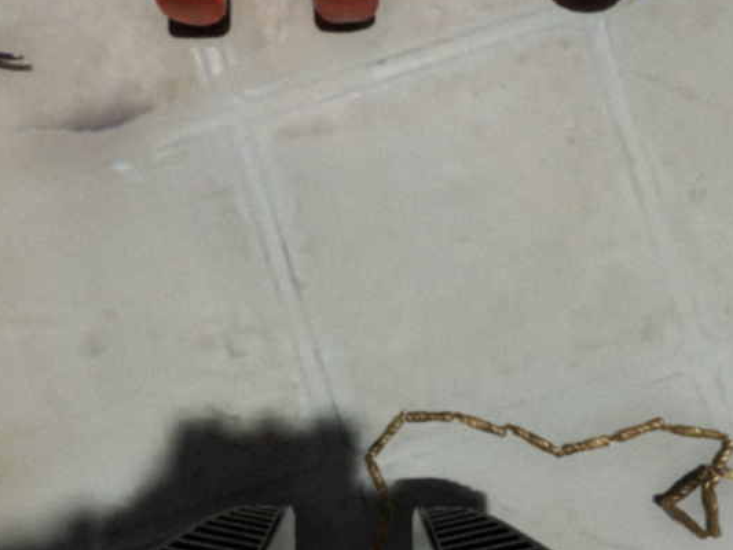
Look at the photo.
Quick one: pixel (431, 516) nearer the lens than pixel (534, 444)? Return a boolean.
True
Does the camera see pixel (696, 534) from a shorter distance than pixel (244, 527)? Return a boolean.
False
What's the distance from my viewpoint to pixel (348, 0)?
0.149 m
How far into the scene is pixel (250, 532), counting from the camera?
0.118 m
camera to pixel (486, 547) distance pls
0.111 m
